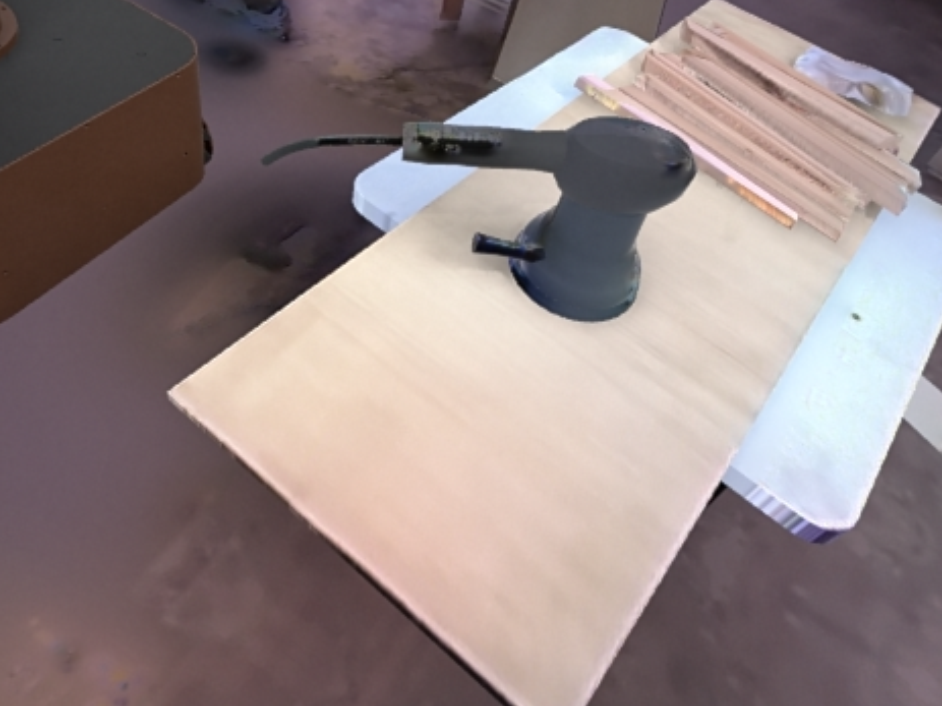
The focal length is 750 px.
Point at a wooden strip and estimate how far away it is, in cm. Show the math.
Location: (780, 186)
Edges: (622, 86), (842, 232)
Apparent span = √((842 - 622)² + (232 - 86)²) = 264 px
Physical span ≈ 28.0 cm
Distance from the camera = focal length × physical span / apparent span = 750 × 28.0 / 264 = 79.5 cm
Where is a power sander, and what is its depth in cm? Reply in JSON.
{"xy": [562, 245], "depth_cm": 61.6}
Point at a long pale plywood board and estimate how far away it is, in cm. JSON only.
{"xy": [487, 542], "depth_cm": 49.3}
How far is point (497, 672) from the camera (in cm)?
44.2
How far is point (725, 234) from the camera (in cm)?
74.2
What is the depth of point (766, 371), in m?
0.63
